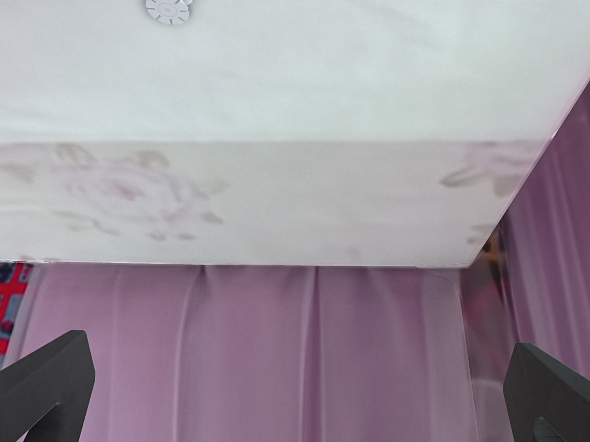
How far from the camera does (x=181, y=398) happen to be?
0.77 meters

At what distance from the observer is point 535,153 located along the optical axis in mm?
554

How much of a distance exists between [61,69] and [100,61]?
4.0 centimetres

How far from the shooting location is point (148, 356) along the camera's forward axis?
2.554 feet

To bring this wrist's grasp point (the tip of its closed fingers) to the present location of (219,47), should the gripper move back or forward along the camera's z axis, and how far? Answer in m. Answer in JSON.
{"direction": "forward", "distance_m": 0.321}

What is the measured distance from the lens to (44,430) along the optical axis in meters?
0.10

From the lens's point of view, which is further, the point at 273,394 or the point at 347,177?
the point at 273,394

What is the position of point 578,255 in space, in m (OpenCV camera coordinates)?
(0.422, 0.051, 0.788)

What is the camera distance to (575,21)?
397 mm

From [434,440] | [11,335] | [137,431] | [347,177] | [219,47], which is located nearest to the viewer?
[219,47]

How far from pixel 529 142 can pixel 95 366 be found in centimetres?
65.1

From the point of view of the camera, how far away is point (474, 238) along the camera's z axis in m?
0.75

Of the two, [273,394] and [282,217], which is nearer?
[282,217]

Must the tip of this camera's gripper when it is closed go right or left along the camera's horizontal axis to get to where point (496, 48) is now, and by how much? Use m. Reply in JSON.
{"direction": "right", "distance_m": 0.161}

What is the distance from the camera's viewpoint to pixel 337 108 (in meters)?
0.50

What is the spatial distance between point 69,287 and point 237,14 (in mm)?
598

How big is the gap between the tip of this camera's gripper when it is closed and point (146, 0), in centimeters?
35.2

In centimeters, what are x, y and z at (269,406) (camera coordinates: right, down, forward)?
(-3.6, 26.6, 75.8)

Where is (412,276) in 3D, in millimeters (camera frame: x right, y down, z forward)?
(185, 88, 831)

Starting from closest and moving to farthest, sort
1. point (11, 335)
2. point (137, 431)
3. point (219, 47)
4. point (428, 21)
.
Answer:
point (428, 21) < point (219, 47) < point (137, 431) < point (11, 335)

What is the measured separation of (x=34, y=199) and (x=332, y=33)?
474mm

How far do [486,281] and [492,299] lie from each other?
0.094 feet

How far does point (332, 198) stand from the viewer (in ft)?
2.16

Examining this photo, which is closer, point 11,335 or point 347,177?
point 347,177

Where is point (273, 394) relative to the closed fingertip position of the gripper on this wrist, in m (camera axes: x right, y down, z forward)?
(-0.032, 0.222, 0.652)

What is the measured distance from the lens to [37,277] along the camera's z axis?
34.65 inches

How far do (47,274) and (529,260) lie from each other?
0.78 m
